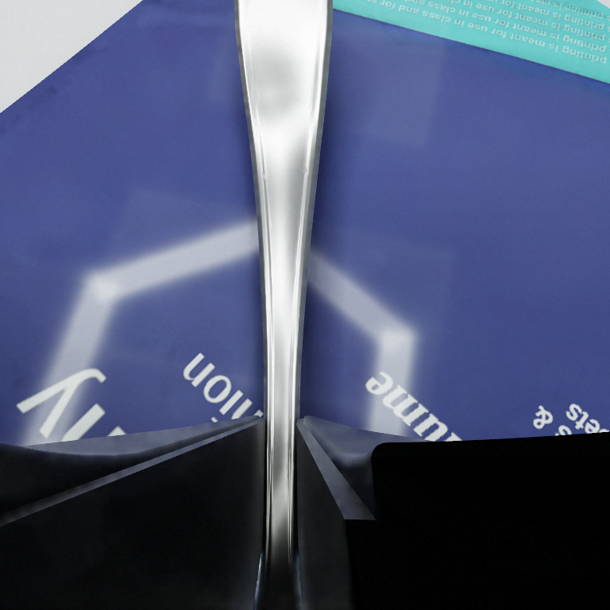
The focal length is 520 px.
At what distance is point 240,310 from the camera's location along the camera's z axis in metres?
0.109

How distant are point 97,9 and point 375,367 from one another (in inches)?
6.89

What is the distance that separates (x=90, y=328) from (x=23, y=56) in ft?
0.438

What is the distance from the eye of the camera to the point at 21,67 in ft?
0.601

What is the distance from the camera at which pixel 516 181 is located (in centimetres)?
11.8

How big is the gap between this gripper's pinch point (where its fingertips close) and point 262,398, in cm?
1.3

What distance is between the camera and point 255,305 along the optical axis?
0.358 ft

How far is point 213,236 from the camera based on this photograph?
114 mm

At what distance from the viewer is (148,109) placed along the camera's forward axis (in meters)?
0.124

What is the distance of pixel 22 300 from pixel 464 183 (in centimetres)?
10.0

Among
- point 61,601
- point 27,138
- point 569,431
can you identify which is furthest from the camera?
point 27,138

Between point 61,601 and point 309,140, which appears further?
point 309,140

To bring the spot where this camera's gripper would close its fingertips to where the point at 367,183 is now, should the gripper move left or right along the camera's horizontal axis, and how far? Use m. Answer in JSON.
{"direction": "right", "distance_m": 0.019}

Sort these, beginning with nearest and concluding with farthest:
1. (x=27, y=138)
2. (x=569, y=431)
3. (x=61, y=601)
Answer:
(x=61, y=601), (x=569, y=431), (x=27, y=138)

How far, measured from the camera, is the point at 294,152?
0.103m

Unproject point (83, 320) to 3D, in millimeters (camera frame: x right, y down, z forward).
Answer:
(-46, 3, 108)

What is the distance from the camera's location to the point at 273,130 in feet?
0.340

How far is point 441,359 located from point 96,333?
0.071 m

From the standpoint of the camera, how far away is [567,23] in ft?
0.432

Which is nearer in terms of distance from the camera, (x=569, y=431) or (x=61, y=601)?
(x=61, y=601)

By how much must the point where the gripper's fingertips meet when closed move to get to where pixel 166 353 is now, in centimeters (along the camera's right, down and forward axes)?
(-2.4, -1.4, 1.4)

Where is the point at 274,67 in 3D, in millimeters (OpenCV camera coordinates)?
(-6, -48, 104)

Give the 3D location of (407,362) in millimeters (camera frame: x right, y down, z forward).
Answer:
(21, 12, 105)

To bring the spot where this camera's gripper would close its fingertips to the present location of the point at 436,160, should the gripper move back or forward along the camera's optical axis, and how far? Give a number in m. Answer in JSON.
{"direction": "forward", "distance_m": 0.028}

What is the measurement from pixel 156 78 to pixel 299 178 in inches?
2.11

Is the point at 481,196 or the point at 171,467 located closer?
the point at 171,467
